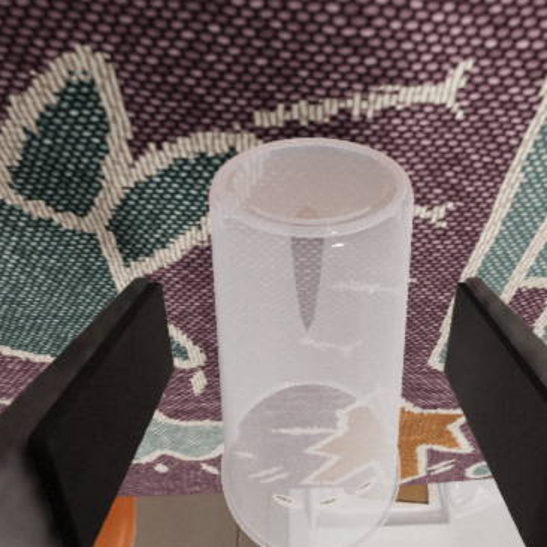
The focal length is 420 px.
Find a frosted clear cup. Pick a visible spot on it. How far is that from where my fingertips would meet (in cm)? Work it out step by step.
Where the fingertips would meet: at (307, 327), depth ≈ 11.3 cm
Frosted clear cup: at (284, 470), depth ≈ 12.8 cm
Forward = object depth − fingertip depth = 12.8 − 11.3 = 1.5 cm
Right of the fingertips ≈ -0.7 cm
Down from the fingertips ≈ 4.7 cm
Total distance = √(forward² + right² + down²) = √(1.5² + (-0.7)² + 4.7²) = 5.0 cm
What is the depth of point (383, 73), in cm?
10.7
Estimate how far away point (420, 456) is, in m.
0.30
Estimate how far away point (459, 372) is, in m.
0.11
